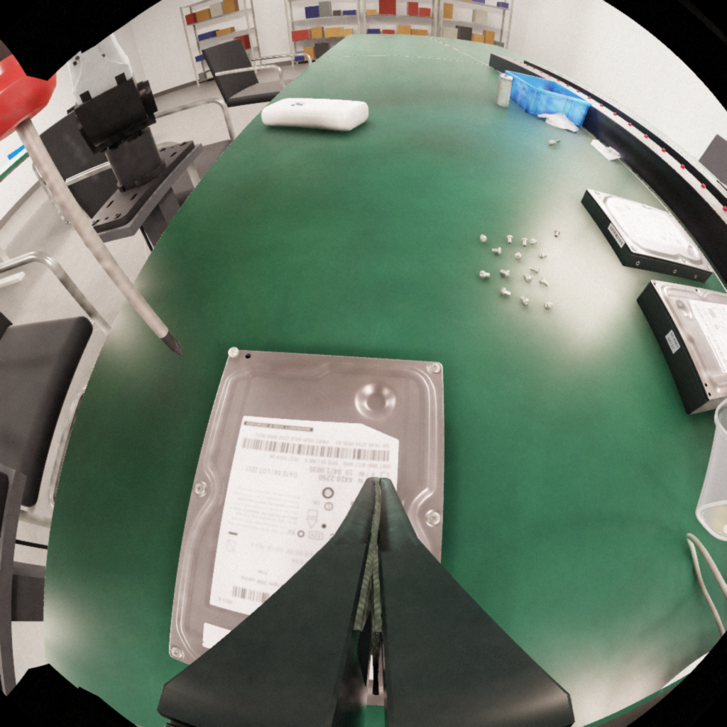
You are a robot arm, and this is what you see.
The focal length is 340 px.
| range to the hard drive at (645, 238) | 8.5 inches |
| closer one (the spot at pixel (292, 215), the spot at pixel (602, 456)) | the spot at pixel (602, 456) |
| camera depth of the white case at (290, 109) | 13.9 inches |
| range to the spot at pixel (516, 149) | 13.3 inches |
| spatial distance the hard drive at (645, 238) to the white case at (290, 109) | 17.4 inches |
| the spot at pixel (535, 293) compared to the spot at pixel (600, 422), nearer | the spot at pixel (600, 422) |
